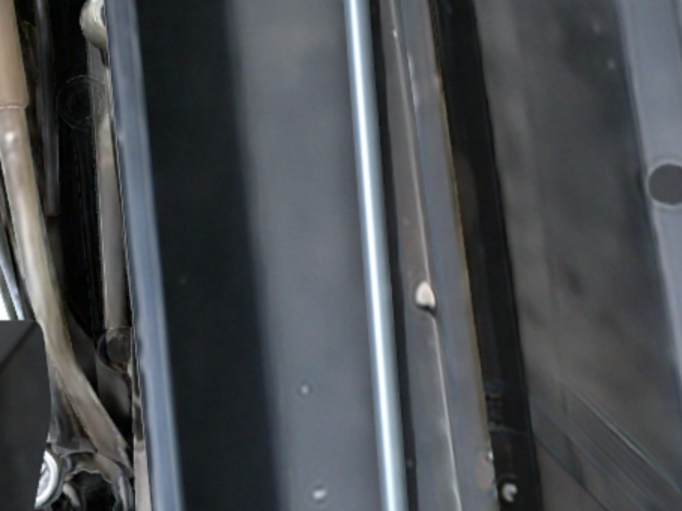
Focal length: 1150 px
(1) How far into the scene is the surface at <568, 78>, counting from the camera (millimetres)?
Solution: 335 millimetres
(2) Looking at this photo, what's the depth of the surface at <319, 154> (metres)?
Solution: 0.386 metres
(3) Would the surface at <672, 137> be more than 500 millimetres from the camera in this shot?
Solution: No
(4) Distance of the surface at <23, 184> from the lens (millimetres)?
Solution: 429 millimetres
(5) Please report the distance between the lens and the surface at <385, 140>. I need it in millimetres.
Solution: 390 millimetres
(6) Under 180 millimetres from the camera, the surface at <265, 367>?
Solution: No
